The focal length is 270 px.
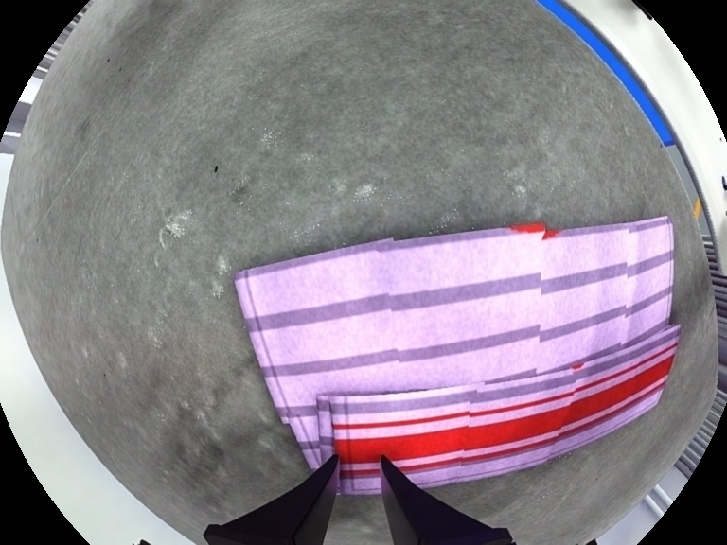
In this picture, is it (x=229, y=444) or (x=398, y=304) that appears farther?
(x=229, y=444)

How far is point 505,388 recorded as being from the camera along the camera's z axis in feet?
0.377

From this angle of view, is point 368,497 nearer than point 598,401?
No

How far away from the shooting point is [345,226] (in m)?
0.125

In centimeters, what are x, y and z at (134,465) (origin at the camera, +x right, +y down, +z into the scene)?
(-28.3, 23.8, 17.7)

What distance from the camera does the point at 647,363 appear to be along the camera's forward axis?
0.106 metres

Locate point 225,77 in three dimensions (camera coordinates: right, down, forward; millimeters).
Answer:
(-85, -120, 117)

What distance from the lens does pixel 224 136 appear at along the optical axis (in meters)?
0.122

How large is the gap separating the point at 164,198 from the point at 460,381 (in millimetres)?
200

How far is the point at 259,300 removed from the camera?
11.8 centimetres

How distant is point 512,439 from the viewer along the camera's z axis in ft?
0.392

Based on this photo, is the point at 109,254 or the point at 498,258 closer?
the point at 498,258

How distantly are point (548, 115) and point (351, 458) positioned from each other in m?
0.221

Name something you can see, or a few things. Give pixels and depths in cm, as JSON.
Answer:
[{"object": "tea towel", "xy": [470, 316], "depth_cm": 11.3}]

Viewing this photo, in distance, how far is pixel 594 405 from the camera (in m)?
0.113

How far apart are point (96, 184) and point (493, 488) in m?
0.407

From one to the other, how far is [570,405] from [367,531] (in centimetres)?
19.8

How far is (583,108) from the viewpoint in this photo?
10.4 centimetres
